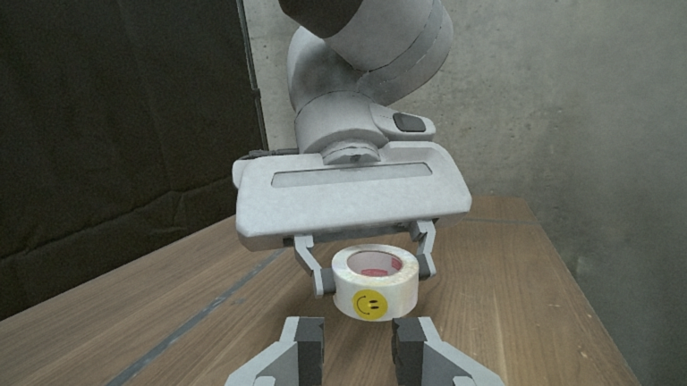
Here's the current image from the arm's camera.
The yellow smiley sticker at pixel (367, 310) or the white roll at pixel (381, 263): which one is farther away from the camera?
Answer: the white roll
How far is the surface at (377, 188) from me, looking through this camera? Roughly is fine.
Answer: around 26 centimeters
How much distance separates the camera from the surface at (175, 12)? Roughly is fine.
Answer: around 72 centimeters
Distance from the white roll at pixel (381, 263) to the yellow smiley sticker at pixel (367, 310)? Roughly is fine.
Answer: around 6 centimeters
